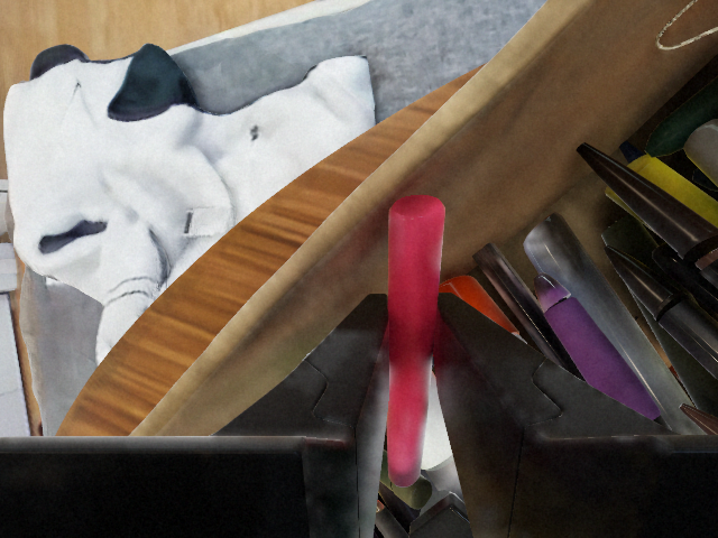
A straight line from the point at (250,56) to the pink stick at (407,353) would be 806 millimeters long.
Of the pink stick at (407,353) and the point at (183,228), the shallower in depth is the pink stick at (407,353).
The point at (250,56) is more remote from the camera than the point at (499,462) by 737 millimeters.
From the camera's viewpoint, the closer of the point at (366,183) and the point at (176,185) is the point at (366,183).
